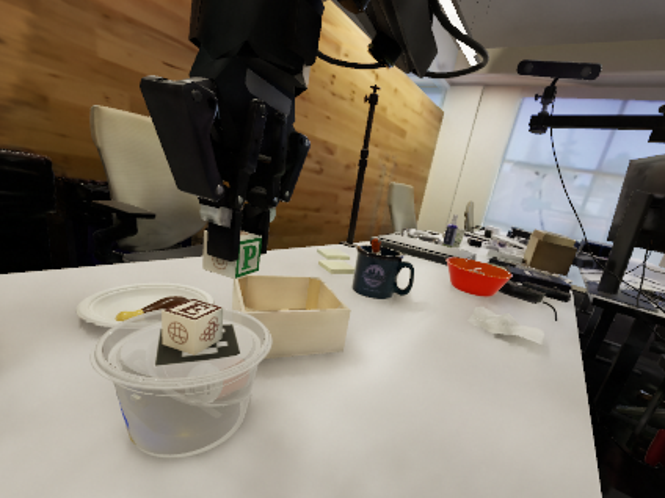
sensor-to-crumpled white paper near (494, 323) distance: 22.9 inches
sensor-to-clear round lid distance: 8.4 inches
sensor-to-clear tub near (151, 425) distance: 8.2 inches
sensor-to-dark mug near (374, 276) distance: 24.1 inches
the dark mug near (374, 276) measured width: 5.0 inches
